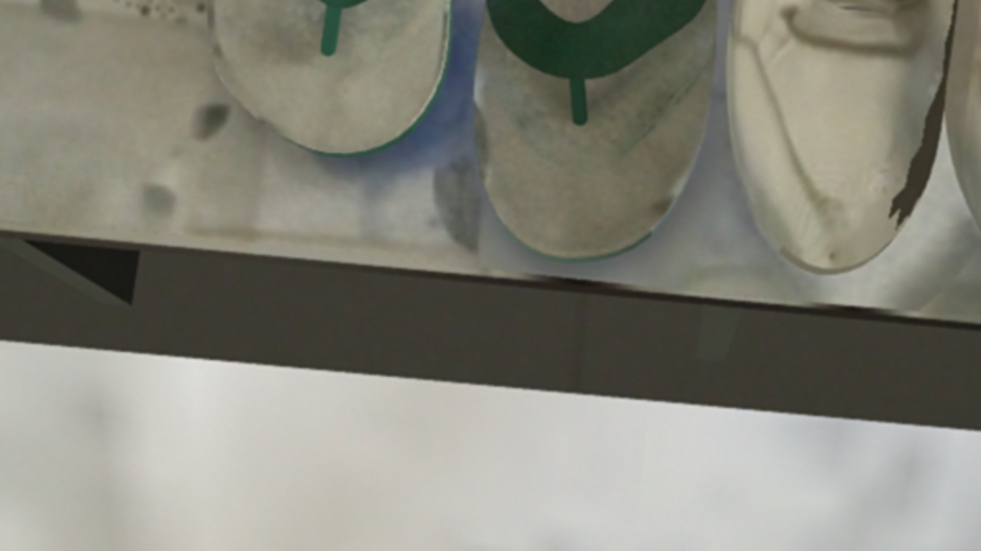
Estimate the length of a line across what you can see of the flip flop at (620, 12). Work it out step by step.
Actual size ≈ 10.7 cm
Opposite edges: (484, 7), (717, 17)
Apparent size = √((717 - 484)² + (17 - 7)²) = 233 px
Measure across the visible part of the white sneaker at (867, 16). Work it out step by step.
Actual size ≈ 10.4 cm
Opposite edges: (734, 1), (954, 26)
Apparent size = √((954 - 734)² + (26 - 1)²) = 221 px
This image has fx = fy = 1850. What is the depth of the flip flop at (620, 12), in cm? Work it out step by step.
Distance from the camera = focal length × actual size / apparent size = 1850 × 10.7 / 233 = 85.0 cm
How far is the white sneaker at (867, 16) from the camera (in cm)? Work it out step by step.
Distance from the camera = focal length × actual size / apparent size = 1850 × 10.4 / 221 = 87.1 cm
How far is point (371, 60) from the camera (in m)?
0.827
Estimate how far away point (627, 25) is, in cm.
82.0
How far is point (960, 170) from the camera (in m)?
0.851
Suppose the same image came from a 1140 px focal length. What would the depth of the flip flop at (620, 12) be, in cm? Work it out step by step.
Distance from the camera = focal length × actual size / apparent size = 1140 × 10.7 / 233 = 52.4 cm
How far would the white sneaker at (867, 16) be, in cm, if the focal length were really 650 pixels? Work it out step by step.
Distance from the camera = focal length × actual size / apparent size = 650 × 10.4 / 221 = 30.6 cm
